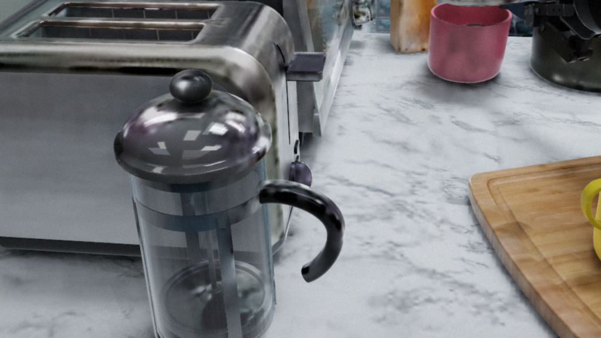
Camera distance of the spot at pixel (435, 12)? approximately 945 millimeters
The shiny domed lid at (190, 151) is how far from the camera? approximately 427 millimeters
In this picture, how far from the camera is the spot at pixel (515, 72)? approximately 954 millimeters
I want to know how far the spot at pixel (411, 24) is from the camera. approximately 995 millimeters
